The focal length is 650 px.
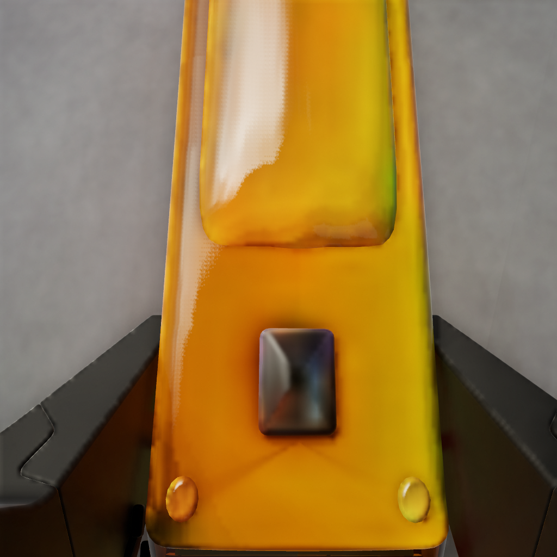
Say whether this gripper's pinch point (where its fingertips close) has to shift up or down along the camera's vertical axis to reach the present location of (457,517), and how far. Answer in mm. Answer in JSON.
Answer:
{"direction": "down", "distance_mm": 25}

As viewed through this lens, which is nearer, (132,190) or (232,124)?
(232,124)

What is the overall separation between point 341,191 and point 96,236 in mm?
84

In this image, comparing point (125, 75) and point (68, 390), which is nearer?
point (68, 390)

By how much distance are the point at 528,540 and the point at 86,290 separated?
4.60 inches

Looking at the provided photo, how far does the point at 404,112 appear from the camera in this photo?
11.3 centimetres

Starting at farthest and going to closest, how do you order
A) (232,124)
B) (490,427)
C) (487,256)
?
(487,256) → (232,124) → (490,427)

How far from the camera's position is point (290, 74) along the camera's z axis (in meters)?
0.108

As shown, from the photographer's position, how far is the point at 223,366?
9.7 cm

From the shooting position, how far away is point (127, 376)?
3.72 inches

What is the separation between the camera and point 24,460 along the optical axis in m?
0.075

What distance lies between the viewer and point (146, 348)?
103 mm

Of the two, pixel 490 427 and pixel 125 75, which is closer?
pixel 490 427

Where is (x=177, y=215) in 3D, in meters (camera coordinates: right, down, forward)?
(-0.017, -0.010, 0.107)

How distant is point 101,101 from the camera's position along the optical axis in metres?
0.179

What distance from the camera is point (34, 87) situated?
180 mm

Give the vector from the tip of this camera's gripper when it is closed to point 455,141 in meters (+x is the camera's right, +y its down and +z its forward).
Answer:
(0.045, -0.048, 0.053)

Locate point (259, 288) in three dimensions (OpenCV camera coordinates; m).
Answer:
(-0.003, 0.001, 0.101)

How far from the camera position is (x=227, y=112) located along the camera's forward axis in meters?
0.107

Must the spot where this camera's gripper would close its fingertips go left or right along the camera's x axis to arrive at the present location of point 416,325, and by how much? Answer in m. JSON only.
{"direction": "right", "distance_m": 0.019}

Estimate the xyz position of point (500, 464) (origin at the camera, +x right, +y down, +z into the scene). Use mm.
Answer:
(28, 24, 83)

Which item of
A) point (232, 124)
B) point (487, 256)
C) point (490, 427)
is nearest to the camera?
point (490, 427)

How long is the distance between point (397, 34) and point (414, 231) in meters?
0.039

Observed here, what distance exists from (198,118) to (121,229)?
6.2 centimetres

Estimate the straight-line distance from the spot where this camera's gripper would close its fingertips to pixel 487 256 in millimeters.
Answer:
67
